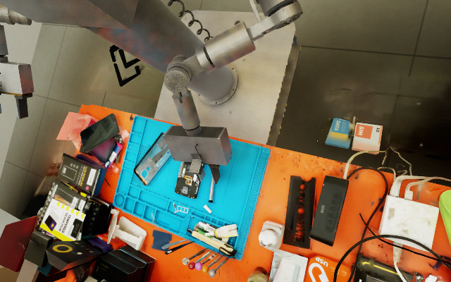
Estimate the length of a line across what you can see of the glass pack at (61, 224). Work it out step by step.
Actual span ≈ 10.4 cm
Endpoints: (56, 236), (70, 207)
Span in pixels = √((70 − 56)² + (236 − 207)²) = 32 px
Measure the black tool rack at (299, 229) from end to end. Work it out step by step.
Actual span ≈ 16.2 cm
Endpoints: (296, 246), (303, 179)
Span in pixels = √((303 − 296)² + (246 − 179)²) = 67 px
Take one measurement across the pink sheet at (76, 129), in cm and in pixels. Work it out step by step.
Actual span ≈ 11.0 cm
Endpoints: (71, 140), (85, 114)
Span in pixels = √((85 − 71)² + (140 − 114)²) = 30 px
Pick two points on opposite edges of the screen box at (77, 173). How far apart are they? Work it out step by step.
Actual span ≈ 8.3 cm
Endpoints: (73, 184), (83, 162)
Span in pixels = √((83 − 73)² + (184 − 162)²) = 24 px
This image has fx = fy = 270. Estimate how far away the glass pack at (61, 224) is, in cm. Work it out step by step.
Depth = focal length × actual span ÷ span in pixels = 270 × 10.4 ÷ 32 = 87.8 cm
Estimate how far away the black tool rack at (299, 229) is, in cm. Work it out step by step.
Depth = focal length × actual span ÷ span in pixels = 270 × 16.2 ÷ 67 = 65.3 cm
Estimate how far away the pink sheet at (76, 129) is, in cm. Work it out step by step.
Depth = focal length × actual span ÷ span in pixels = 270 × 11.0 ÷ 30 = 99.0 cm
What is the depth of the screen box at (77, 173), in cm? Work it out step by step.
Depth = focal length × actual span ÷ span in pixels = 270 × 8.3 ÷ 24 = 93.4 cm
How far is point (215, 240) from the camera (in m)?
0.733
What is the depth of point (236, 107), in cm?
108.9
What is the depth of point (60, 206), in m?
0.841
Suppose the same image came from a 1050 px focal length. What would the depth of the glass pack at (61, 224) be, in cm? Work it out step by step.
Depth = focal length × actual span ÷ span in pixels = 1050 × 10.4 ÷ 32 = 341.2 cm
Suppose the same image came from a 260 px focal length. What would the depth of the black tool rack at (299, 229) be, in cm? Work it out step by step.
Depth = focal length × actual span ÷ span in pixels = 260 × 16.2 ÷ 67 = 62.9 cm
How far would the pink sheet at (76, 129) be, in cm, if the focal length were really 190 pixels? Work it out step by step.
Depth = focal length × actual span ÷ span in pixels = 190 × 11.0 ÷ 30 = 69.7 cm
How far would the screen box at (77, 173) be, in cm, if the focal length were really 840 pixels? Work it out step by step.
Depth = focal length × actual span ÷ span in pixels = 840 × 8.3 ÷ 24 = 290.5 cm
